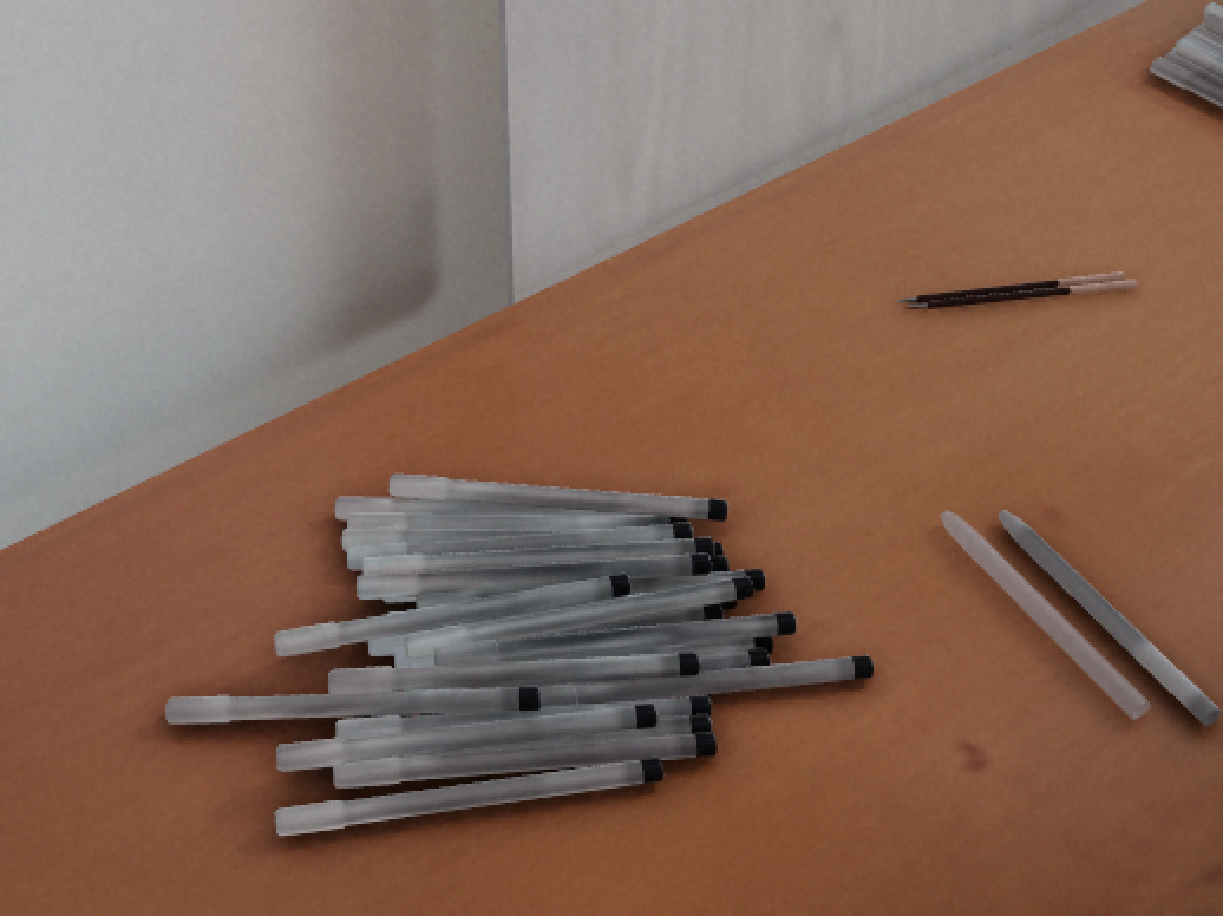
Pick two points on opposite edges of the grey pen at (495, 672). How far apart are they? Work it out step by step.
Physical size: about 14.5 cm
Edge pixels: (328, 682), (698, 662)
Apparent size = sqrt((698 - 328)^2 + (682 - 662)^2) = 371 px
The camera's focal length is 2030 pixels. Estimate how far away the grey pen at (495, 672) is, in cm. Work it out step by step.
Depth = focal length * physical size / apparent size = 2030 * 14.5 / 371 = 79.3 cm
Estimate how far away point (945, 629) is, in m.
0.836
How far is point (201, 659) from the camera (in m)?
0.822
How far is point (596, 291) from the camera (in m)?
1.015
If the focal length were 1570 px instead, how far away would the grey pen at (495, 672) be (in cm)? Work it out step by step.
Depth = focal length * physical size / apparent size = 1570 * 14.5 / 371 = 61.4 cm
